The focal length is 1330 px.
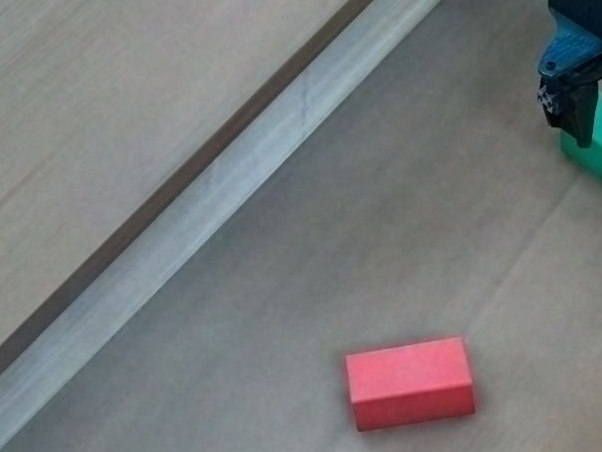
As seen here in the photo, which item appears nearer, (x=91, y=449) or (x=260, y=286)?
(x=91, y=449)

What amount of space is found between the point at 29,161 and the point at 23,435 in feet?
0.516

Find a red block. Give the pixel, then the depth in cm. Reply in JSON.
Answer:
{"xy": [423, 391], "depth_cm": 66.2}

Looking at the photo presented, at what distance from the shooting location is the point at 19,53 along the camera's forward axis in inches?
28.19

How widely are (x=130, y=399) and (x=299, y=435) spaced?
9.8cm

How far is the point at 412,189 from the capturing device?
0.784m

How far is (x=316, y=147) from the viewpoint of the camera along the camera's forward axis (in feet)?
2.683

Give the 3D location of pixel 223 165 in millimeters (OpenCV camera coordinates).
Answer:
(-45, -35, 767)

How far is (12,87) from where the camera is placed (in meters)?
0.700

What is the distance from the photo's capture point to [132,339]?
74.7 centimetres

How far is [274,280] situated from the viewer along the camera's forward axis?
758 mm

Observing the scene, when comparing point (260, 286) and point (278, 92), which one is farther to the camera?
point (260, 286)

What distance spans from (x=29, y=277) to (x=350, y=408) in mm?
188

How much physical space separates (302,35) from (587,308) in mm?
209

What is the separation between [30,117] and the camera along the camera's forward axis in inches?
26.87

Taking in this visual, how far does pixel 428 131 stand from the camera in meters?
0.811

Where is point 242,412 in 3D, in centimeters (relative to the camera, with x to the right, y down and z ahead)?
(-3.1, 9.9, 70.5)

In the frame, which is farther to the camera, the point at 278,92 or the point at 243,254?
the point at 243,254
